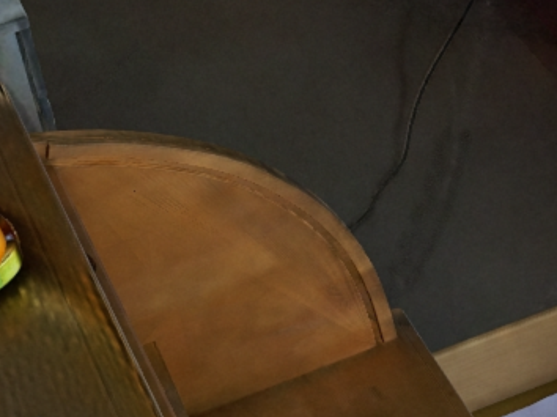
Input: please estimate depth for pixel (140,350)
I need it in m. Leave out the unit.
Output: 1.36
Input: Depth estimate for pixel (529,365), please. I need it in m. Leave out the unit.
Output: 1.93
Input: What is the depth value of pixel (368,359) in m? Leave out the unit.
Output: 1.81
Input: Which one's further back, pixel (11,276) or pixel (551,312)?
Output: pixel (551,312)
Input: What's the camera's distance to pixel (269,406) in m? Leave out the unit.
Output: 1.78
